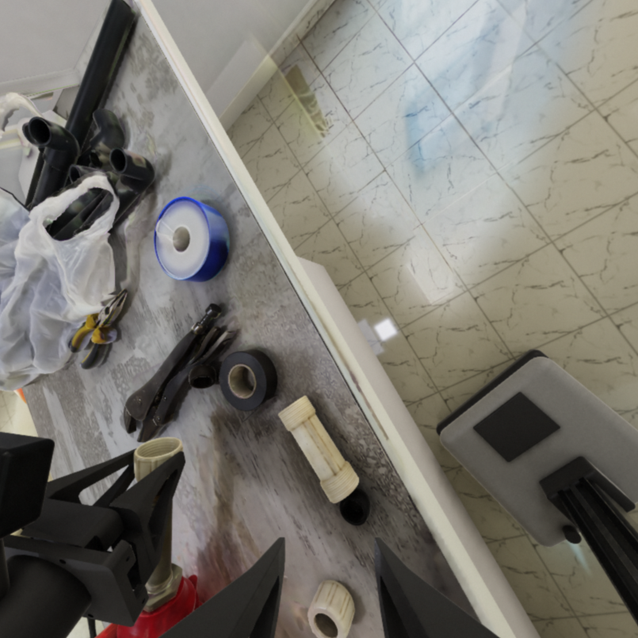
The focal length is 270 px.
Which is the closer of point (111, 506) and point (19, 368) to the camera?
point (111, 506)

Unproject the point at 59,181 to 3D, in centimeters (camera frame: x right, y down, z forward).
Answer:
(-32.6, -17.3, 36.7)

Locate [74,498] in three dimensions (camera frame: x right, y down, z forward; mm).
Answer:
(-178, 135, 202)

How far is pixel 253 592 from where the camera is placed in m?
0.08

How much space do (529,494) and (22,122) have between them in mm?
1484

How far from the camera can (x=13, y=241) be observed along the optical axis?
38.2 centimetres

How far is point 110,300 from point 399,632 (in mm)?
430

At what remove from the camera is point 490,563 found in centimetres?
96.4

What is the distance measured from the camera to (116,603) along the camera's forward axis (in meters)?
0.16

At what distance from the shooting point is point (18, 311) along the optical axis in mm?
389

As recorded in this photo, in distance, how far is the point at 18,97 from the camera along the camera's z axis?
0.36m

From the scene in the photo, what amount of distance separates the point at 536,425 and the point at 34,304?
122.3 centimetres

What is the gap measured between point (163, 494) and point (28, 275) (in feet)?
1.16

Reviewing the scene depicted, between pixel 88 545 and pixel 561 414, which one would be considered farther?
pixel 561 414

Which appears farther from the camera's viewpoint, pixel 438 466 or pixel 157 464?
pixel 438 466

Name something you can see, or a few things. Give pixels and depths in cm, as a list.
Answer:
- cream threaded coupling (298, 415): 22.9 cm
- dark locking pliers (144, 404): 34.3 cm
- black pipe (132, 181): 32.9 cm
- black rubber ring (359, 494): 22.6 cm
- cream plastic nut (331, 628): 23.7 cm

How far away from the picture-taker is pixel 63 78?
396 millimetres

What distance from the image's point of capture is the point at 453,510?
0.96m
